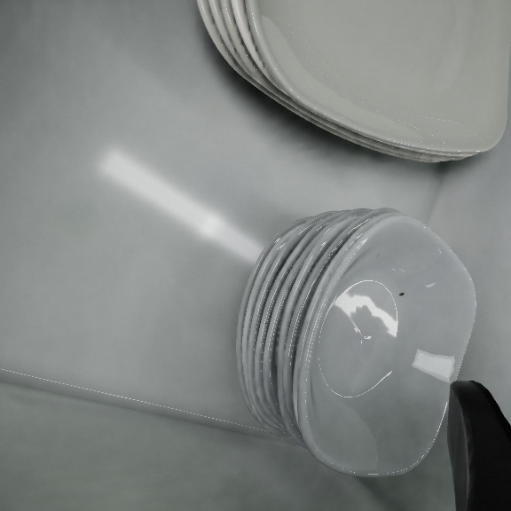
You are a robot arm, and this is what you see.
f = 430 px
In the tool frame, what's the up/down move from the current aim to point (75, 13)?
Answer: Up by 11.3 cm
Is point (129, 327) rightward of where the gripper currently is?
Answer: No
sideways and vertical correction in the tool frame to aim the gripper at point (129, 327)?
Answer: Left by 14.3 cm, down by 2.6 cm
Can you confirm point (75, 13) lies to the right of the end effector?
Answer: No
